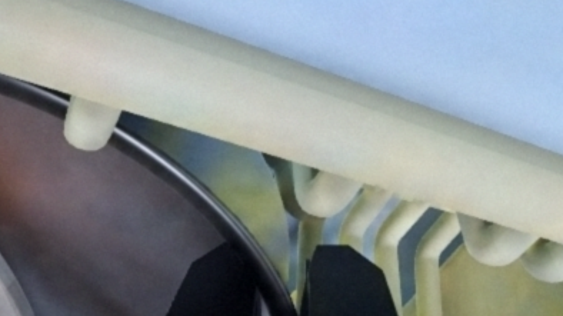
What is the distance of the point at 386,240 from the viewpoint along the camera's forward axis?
14.9cm

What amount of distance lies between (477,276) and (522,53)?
3.08 inches

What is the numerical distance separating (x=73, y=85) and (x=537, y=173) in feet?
0.151

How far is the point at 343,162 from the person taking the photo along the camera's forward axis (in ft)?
0.249

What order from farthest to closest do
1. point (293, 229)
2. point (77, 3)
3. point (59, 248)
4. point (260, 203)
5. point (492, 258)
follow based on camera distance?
point (293, 229) > point (59, 248) > point (260, 203) > point (492, 258) > point (77, 3)

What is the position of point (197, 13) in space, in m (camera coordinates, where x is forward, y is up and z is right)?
(0.071, 0.013, -0.007)

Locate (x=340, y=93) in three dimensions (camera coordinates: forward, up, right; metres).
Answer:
(0.075, 0.006, 0.006)

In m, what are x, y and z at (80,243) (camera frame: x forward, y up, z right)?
(0.140, -0.015, -0.035)

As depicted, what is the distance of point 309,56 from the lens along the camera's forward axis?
75 mm

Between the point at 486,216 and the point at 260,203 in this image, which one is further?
the point at 260,203

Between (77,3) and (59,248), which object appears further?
(59,248)

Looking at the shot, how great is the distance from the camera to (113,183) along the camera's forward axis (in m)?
0.131

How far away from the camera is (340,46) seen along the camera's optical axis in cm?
7.4

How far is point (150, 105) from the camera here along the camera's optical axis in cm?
7.0

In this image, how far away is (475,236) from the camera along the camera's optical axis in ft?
0.306

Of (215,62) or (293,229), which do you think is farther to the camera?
(293,229)

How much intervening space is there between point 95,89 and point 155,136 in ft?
0.093

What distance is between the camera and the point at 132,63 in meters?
0.068

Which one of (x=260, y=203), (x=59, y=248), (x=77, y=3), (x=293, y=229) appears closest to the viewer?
(x=77, y=3)

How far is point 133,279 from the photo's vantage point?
144mm
